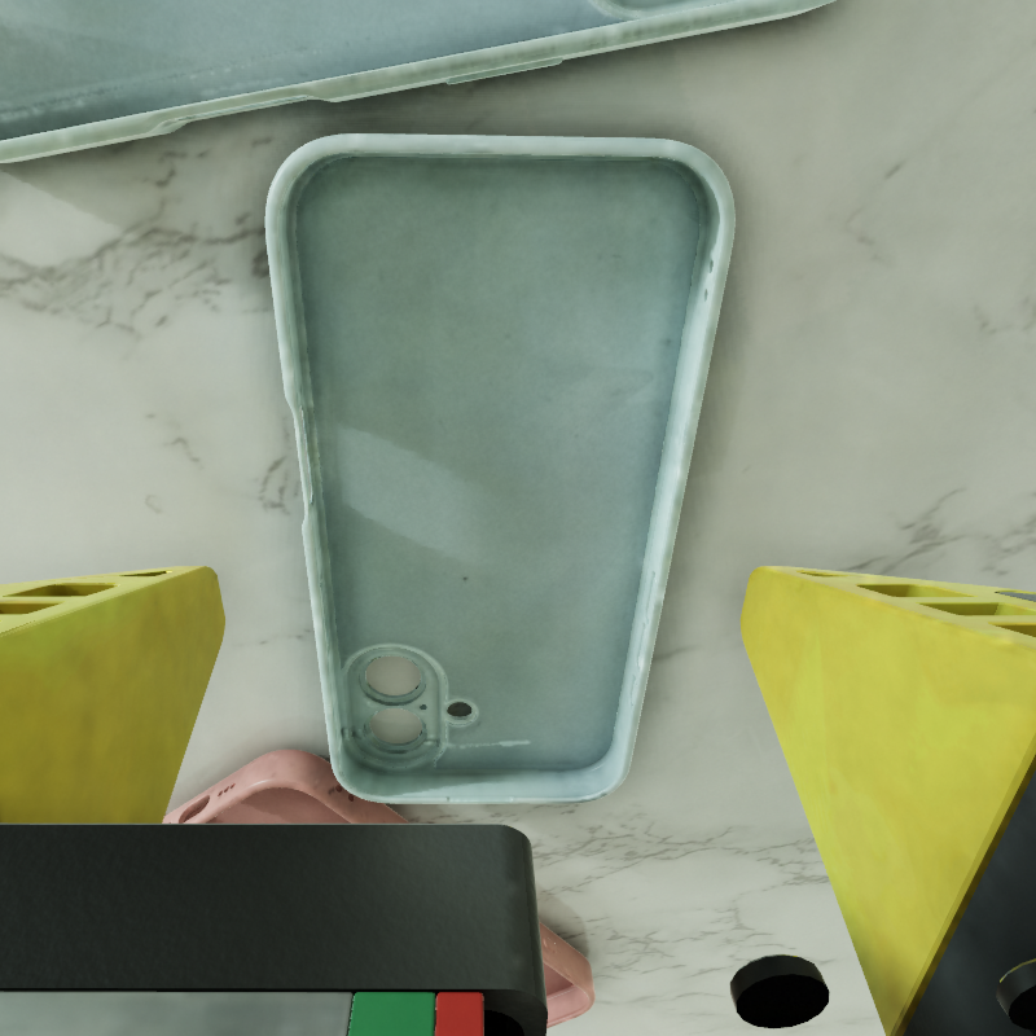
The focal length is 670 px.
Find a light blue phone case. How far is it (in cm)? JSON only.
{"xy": [539, 453], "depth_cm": 13.3}
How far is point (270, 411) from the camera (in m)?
0.132
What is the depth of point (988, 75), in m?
0.104
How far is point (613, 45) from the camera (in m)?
0.093
